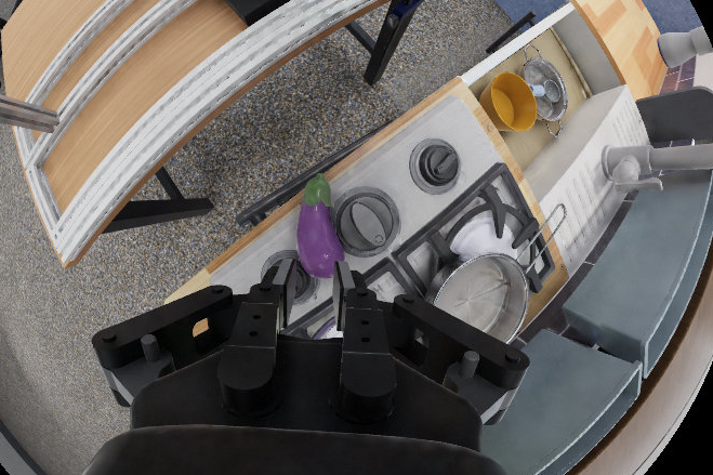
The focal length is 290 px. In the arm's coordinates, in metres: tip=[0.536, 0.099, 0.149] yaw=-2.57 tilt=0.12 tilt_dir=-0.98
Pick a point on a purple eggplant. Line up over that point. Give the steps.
Purple eggplant: pixel (315, 260)
Where the gripper would land: (316, 259)
Gap right in the image ≈ -0.001 m
Gap up in the image ≈ -0.001 m
Image right, in the arm's axes = (cos(yaw), sin(yaw)) = (cos(-2.57), sin(-2.57)) = (-0.841, -0.541)
Image up, in the arm's axes = (-sin(yaw), cos(yaw)) = (0.541, -0.841)
Move = gap right · image right + gap up · image up = -0.001 · (-0.841, -0.541) + (-0.001) · (0.541, -0.841) = (0.000, 0.001) m
Goal = tip + move = (0.536, 0.099) + (0.000, 0.001) = (0.536, 0.100) m
Distance to move = √(0.000² + 0.001²) = 0.001 m
Lined up before moving (within 0.02 m)? 0.001 < 0.02, so yes
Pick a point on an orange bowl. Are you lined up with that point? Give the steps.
Orange bowl: pixel (503, 92)
Where the gripper would land: (316, 259)
Gap right in the image ≈ 0.252 m
Gap up in the image ≈ 0.208 m
Image right, in the arm's axes = (cos(yaw), sin(yaw)) = (cos(-2.57), sin(-2.57)) = (-0.841, -0.541)
Image up, in the arm's axes = (-sin(yaw), cos(yaw)) = (0.541, -0.841)
Move = gap right · image right + gap up · image up = 0.252 · (-0.841, -0.541) + 0.208 · (0.541, -0.841) = (-0.099, -0.311) m
Goal = tip + move = (0.536, 0.099) + (-0.099, -0.311) = (0.437, -0.212) m
Distance to move = √((-0.099)² + (-0.311)²) = 0.326 m
Lined up (within 0.02 m)? 0.326 ≥ 0.02, so no
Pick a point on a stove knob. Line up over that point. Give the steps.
Stove knob: pixel (374, 224)
Where the gripper would land: (316, 259)
Gap right in the image ≈ 0.042 m
Gap up in the image ≈ 0.025 m
Image right, in the arm's axes = (cos(yaw), sin(yaw)) = (cos(-2.57), sin(-2.57)) = (-0.841, -0.541)
Image up, in the arm's axes = (-sin(yaw), cos(yaw)) = (0.541, -0.841)
Move = gap right · image right + gap up · image up = 0.042 · (-0.841, -0.541) + 0.025 · (0.541, -0.841) = (-0.022, -0.044) m
Goal = tip + move = (0.536, 0.099) + (-0.022, -0.044) = (0.514, 0.055) m
Distance to move = √((-0.022)² + (-0.044)²) = 0.049 m
Lined up before moving (within 0.02 m)? 0.049 ≥ 0.02, so no
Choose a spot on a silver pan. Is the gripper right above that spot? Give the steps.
Silver pan: pixel (482, 290)
Where the gripper would land: (316, 259)
Gap right in the image ≈ 0.147 m
Gap up in the image ≈ -0.030 m
Image right, in the arm's axes = (cos(yaw), sin(yaw)) = (cos(-2.57), sin(-2.57)) = (-0.841, -0.541)
Image up, in the arm's axes = (-sin(yaw), cos(yaw)) = (0.541, -0.841)
Move = gap right · image right + gap up · image up = 0.147 · (-0.841, -0.541) + (-0.030) · (0.541, -0.841) = (-0.140, -0.054) m
Goal = tip + move = (0.536, 0.099) + (-0.140, -0.054) = (0.396, 0.045) m
Distance to move = √((-0.140)² + (-0.054)²) = 0.150 m
Lined up (within 0.02 m)? 0.150 ≥ 0.02, so no
